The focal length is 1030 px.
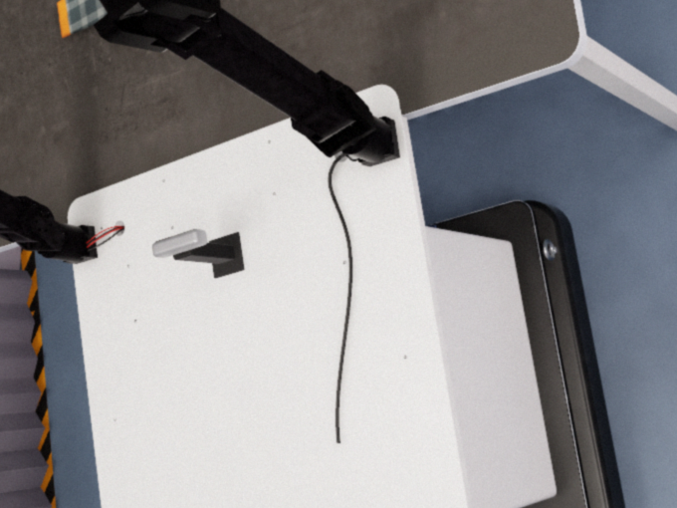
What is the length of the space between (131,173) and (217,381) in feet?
1.269

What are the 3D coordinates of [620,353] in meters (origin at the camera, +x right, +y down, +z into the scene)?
(0.560, 0.196, 2.005)

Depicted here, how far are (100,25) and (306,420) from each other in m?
0.647

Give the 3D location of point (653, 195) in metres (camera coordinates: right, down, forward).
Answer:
(0.619, -0.115, 1.989)

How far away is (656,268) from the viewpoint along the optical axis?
197.5 cm

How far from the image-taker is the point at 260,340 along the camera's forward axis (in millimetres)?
1555

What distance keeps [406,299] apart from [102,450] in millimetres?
638

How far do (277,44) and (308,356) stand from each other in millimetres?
472

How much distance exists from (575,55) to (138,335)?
32.92 inches

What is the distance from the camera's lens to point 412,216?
4.640 feet

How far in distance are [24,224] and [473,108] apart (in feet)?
3.324

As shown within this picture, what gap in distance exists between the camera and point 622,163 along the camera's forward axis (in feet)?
6.660

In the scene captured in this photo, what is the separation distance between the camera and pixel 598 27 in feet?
6.824

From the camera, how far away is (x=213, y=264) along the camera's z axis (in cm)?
161.1

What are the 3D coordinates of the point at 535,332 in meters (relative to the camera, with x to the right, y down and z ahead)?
(0.379, 0.151, 1.963)

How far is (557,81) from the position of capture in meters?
2.126

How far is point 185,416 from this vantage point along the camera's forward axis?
163.1 cm

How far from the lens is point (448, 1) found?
1.406m
